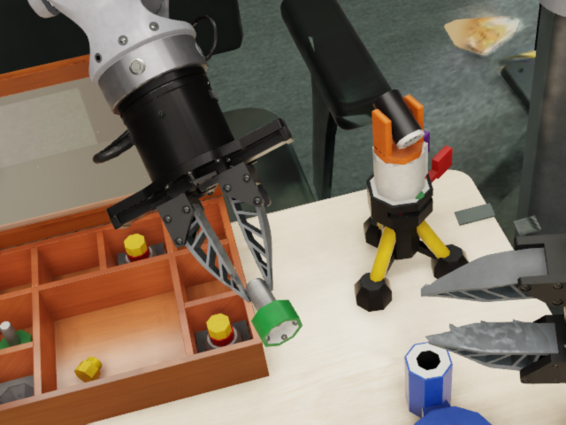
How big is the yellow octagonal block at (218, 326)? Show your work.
Physical span ≈ 2.3 cm
Edges: (215, 314), (222, 339)
Apparent span = √((222 − 215)² + (339 − 314)²) = 26 px
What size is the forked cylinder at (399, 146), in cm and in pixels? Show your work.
Physical span ≈ 9.9 cm
Edges: (398, 89), (401, 200)
Apparent span = √((401 − 398)² + (200 − 89)²) = 111 px
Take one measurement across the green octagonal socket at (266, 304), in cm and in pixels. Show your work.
Physical span ≈ 4.9 cm
Edges: (252, 279), (287, 340)
Apparent span = √((287 − 252)² + (340 − 279)²) = 70 px
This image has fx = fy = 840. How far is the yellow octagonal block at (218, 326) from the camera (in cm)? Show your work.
Depth = focal length × physical span / apparent span = 840 × 2.3 / 26 = 74.3 cm
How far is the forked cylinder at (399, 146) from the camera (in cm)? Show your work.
Depth = focal length × physical span / apparent span = 840 × 9.9 / 111 = 74.9 cm
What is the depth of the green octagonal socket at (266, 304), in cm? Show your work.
Depth = focal length × physical span / apparent span = 840 × 4.9 / 70 = 58.8 cm
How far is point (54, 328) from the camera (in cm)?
82.6
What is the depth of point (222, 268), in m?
0.59
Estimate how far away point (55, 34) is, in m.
1.16
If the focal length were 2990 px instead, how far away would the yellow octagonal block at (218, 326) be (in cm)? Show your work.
Depth = focal length × physical span / apparent span = 2990 × 2.3 / 26 = 264.5 cm
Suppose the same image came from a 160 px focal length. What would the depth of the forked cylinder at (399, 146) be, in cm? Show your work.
Depth = focal length × physical span / apparent span = 160 × 9.9 / 111 = 14.3 cm
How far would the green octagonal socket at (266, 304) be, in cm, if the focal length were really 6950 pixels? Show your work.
Depth = focal length × physical span / apparent span = 6950 × 4.9 / 70 = 486.5 cm
